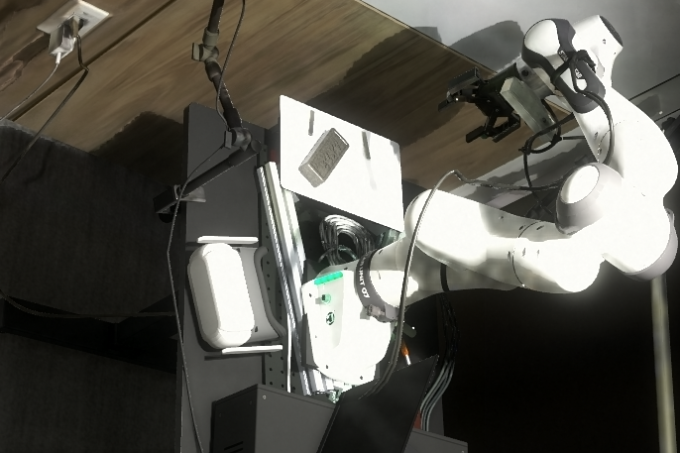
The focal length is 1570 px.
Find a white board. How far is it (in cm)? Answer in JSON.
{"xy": [366, 169], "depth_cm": 302.9}
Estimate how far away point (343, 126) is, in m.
3.037
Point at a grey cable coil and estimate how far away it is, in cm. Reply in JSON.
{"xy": [367, 242], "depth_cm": 300.2}
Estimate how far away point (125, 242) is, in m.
3.596
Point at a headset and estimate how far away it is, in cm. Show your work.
Position in the image: (228, 323)
Edge pixels: (222, 237), (247, 352)
Apparent span = sqrt((247 - 222)^2 + (352 - 237)^2) = 118 px
Actual span: about 20.8 cm
Distance from the camera = focal length * actual span / apparent span = 1570 * 20.8 / 118 = 276.7 cm
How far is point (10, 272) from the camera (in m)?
3.362
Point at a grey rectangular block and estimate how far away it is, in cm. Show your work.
Position in the image: (326, 154)
Edge pixels: (311, 148), (336, 166)
Apparent span = sqrt((336 - 311)^2 + (166 - 148)^2) = 31 px
Actual span: about 5.6 cm
Distance from the camera = focal length * actual span / apparent span = 1570 * 5.6 / 31 = 283.6 cm
